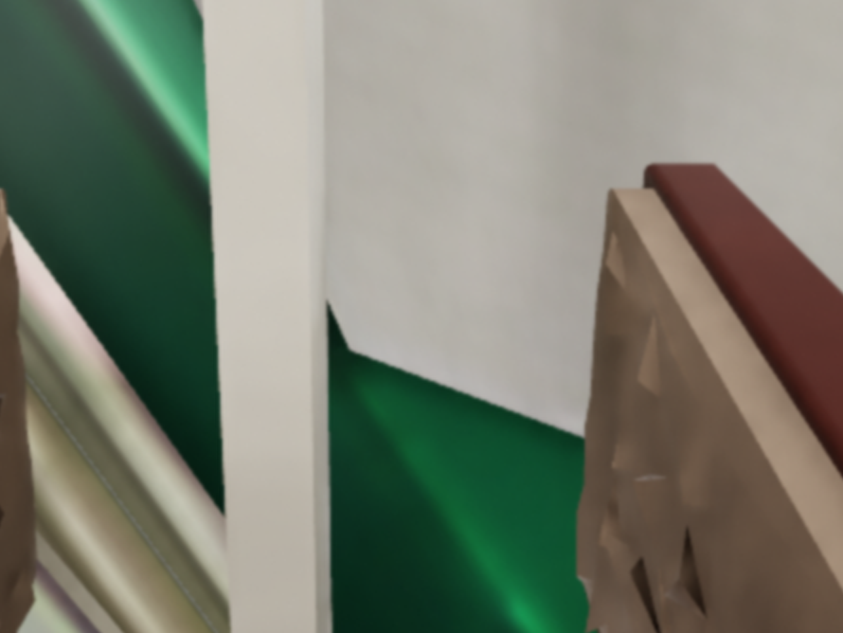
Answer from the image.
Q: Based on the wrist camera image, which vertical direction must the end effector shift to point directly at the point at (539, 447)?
Down.
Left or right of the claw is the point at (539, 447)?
Right.
